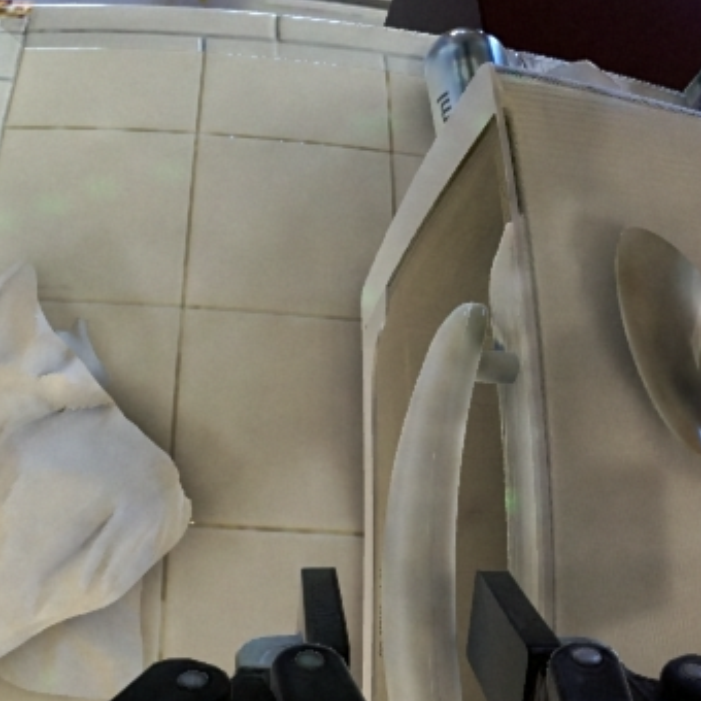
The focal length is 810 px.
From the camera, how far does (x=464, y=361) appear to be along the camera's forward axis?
194 millimetres

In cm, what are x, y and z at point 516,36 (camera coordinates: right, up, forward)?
(18.8, 35.1, 85.3)

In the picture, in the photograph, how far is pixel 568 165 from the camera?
0.758 feet

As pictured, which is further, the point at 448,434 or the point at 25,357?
the point at 25,357

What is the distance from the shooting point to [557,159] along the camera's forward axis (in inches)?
9.10

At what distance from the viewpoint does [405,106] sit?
1.588 feet

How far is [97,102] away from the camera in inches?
17.51

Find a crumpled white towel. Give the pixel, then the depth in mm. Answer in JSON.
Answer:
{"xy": [36, 520], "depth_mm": 321}

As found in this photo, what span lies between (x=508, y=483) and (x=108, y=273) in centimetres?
26.9

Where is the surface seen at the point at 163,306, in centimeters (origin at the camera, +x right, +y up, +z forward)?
(-9.3, 2.4, 40.4)

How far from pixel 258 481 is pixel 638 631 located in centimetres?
22.9

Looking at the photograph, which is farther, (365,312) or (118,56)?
(118,56)

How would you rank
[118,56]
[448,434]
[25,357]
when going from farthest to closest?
1. [118,56]
2. [25,357]
3. [448,434]

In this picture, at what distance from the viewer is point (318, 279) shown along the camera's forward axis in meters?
0.427

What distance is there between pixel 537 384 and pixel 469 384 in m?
0.021

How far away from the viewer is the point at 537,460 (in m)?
0.194

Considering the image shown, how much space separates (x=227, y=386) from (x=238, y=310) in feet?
0.137

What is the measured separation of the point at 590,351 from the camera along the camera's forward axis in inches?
8.21
